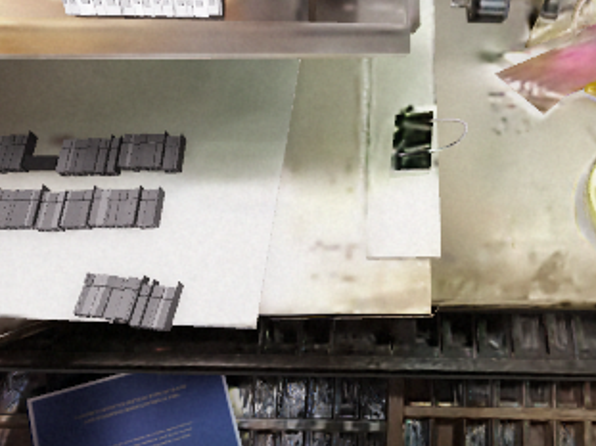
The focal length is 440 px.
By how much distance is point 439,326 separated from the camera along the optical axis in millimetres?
423

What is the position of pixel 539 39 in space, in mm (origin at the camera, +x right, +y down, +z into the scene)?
(245, -182, 434)

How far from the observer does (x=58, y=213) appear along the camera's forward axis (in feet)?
0.935

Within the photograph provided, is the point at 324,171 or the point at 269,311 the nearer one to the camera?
the point at 269,311

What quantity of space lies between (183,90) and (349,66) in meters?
0.109

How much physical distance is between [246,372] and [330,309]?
0.752 feet

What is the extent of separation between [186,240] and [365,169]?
0.111 m

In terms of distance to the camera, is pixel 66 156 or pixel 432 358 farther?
pixel 432 358

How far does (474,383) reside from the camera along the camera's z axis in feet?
1.612

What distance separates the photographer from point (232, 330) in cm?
47.6

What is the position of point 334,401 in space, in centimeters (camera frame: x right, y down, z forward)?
(4.5, 21.2, 50.2)

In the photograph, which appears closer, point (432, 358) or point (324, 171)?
point (324, 171)

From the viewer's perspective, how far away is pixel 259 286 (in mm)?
250

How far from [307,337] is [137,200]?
240 mm

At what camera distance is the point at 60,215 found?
0.284 meters

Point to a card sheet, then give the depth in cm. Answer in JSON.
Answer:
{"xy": [234, 175], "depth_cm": 28.8}

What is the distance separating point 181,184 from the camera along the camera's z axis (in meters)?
0.290

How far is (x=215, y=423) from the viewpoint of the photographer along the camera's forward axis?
20.06 inches
